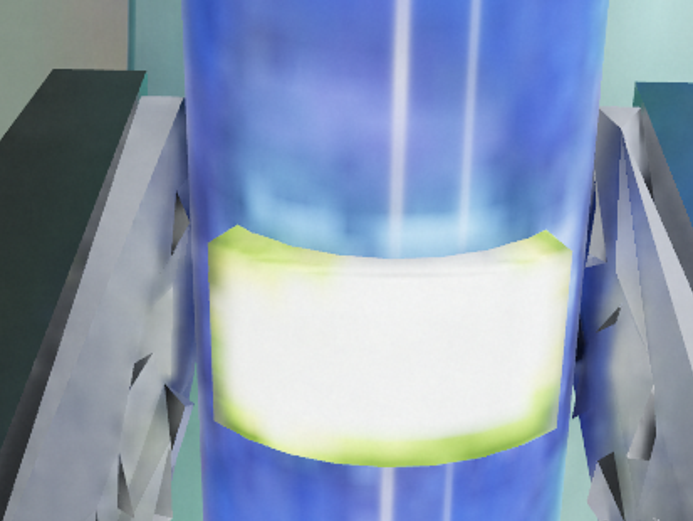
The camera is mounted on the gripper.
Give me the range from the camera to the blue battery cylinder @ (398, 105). about 5.5 cm
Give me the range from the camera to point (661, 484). about 5.0 cm
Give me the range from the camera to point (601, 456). about 6.4 cm
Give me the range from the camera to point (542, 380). about 6.1 cm
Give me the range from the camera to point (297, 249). about 5.8 cm
